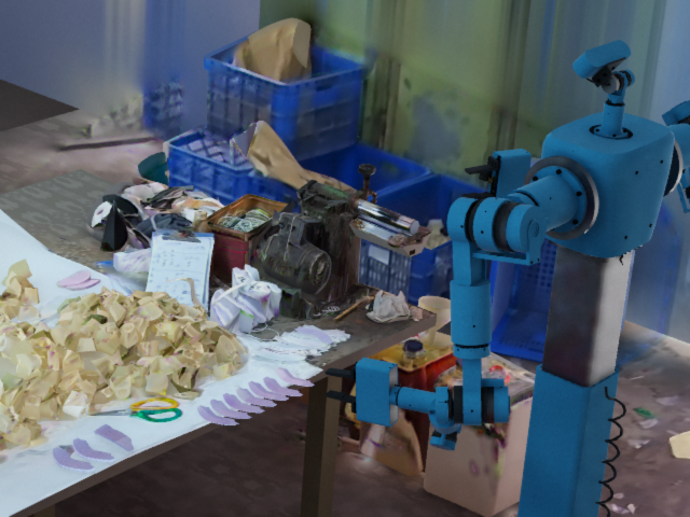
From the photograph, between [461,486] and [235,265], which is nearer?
[235,265]

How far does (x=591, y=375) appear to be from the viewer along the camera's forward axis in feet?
12.913

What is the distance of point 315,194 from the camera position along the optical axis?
4.572m

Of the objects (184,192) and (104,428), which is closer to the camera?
(104,428)

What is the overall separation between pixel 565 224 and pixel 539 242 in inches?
8.00

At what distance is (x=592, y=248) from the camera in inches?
148.38

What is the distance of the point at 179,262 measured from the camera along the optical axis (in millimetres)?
4514

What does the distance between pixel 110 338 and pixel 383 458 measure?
54.28 inches

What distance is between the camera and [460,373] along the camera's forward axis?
16.233 ft

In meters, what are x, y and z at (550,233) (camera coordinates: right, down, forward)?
(0.425, -0.052, 3.744)

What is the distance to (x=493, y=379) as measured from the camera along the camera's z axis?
144.09 inches

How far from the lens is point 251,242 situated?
4.598 meters

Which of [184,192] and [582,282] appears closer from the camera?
[582,282]

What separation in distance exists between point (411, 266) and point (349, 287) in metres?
1.408

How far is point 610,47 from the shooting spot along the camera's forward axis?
3.759m

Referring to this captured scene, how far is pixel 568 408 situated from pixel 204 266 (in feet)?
3.428

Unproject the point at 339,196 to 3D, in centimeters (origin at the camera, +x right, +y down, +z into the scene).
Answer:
(-1.5, -15.6, 454.2)

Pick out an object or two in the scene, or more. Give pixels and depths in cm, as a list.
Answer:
- machine (330, 277): 454.0 cm
